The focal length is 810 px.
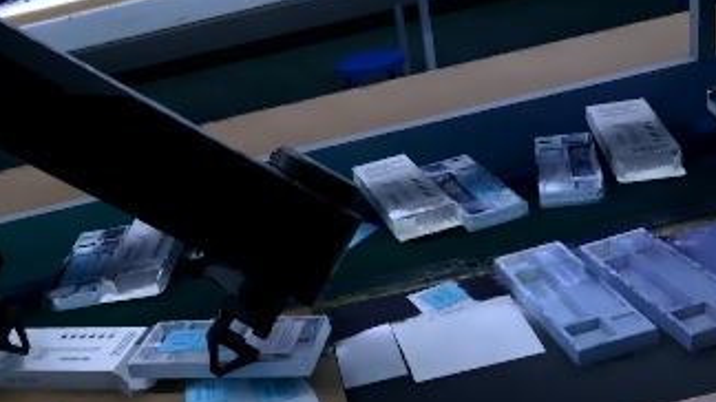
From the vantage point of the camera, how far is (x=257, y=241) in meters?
0.626

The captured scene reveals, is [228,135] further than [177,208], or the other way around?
[228,135]

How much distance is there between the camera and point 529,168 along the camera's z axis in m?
1.486

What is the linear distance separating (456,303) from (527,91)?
892 mm

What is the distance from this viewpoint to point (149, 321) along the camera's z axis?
47.89 inches

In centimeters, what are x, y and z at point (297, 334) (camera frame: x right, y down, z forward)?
(-7.7, 16.9, 101.8)

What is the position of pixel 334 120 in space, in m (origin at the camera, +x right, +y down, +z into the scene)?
(-0.057, -0.191, 1.951)

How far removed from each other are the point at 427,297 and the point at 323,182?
54.6 cm

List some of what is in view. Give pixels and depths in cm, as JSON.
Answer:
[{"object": "empty tray", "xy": [679, 286], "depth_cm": 103.7}, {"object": "white carton", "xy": [403, 199], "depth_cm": 137.9}]

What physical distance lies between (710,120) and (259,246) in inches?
46.29

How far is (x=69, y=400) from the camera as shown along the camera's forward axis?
1.053 meters

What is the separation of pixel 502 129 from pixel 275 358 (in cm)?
87.8

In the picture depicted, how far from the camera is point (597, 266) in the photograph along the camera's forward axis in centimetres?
112.5

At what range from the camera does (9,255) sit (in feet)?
5.062

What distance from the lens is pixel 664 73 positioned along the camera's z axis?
1.815 m

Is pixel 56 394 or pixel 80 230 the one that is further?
pixel 80 230

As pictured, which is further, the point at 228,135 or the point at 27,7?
the point at 228,135

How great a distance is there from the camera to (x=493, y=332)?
3.437 feet
